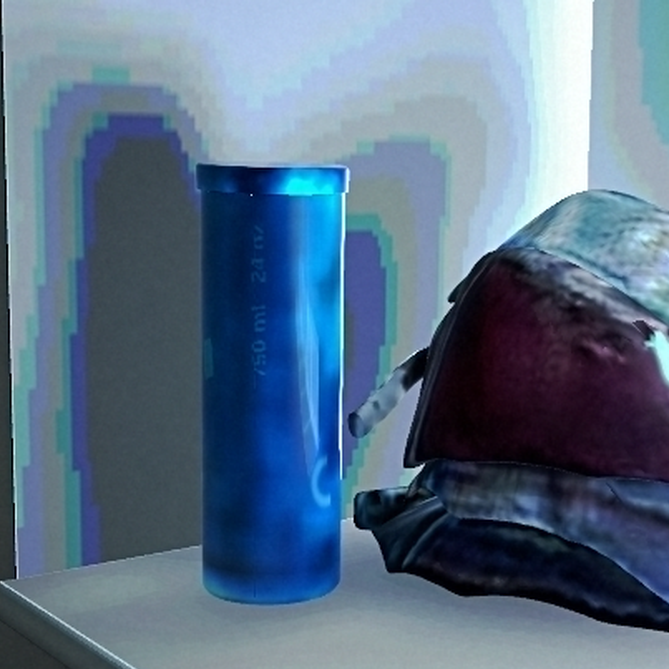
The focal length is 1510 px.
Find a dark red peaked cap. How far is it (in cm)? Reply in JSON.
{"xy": [505, 366], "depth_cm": 72.2}
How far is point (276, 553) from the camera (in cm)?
75.1
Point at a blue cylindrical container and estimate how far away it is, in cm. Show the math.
Position in the image: (276, 246)
Endpoints: (272, 161), (272, 605)
Apparent size = 605 - 161 = 444 px
True size ≈ 22.0 cm
Depth = focal length · true size / apparent size = 1510 · 22.0 / 444 = 74.8 cm
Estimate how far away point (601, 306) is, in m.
0.729
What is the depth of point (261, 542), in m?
0.749
